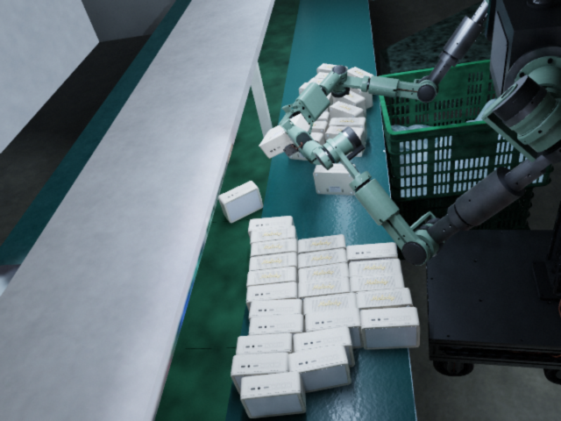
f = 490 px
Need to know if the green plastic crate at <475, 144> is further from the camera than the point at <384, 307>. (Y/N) Y
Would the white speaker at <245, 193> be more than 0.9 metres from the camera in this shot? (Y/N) Y
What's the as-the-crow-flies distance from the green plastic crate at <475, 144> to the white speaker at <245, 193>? about 0.88 metres
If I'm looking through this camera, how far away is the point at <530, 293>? about 1.72 metres
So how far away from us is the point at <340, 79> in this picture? about 1.69 metres
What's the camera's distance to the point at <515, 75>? about 1.06 metres
